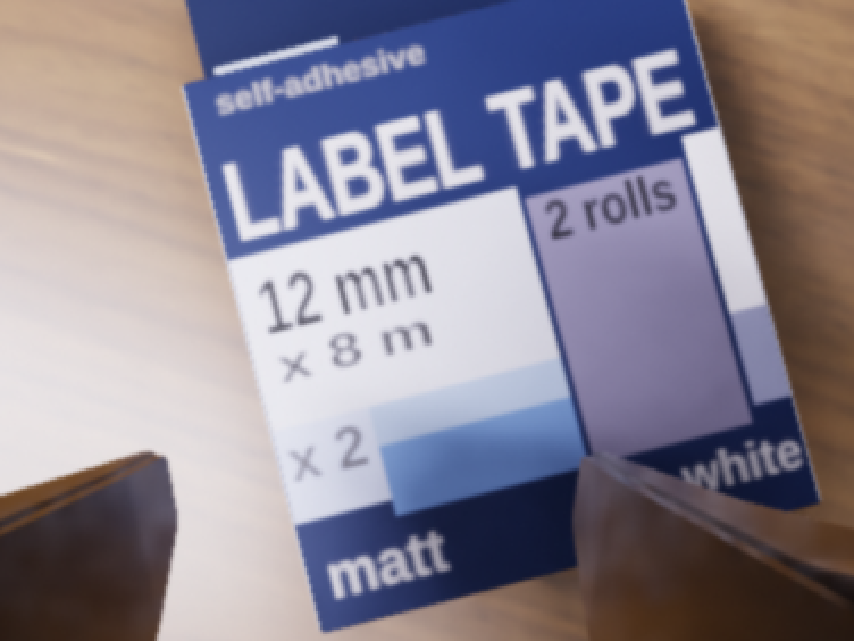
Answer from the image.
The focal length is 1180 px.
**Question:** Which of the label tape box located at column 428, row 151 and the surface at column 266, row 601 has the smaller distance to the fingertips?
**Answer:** label tape box located at column 428, row 151

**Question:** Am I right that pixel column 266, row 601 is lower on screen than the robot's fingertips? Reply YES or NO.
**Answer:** YES

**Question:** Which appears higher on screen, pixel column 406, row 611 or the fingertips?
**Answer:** the fingertips

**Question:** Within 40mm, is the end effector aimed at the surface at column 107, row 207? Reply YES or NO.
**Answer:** NO

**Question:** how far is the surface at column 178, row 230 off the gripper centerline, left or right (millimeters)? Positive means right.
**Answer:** -37

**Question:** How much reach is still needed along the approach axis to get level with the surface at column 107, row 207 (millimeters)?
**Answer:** 87

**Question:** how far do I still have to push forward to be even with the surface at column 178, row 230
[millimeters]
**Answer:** 84

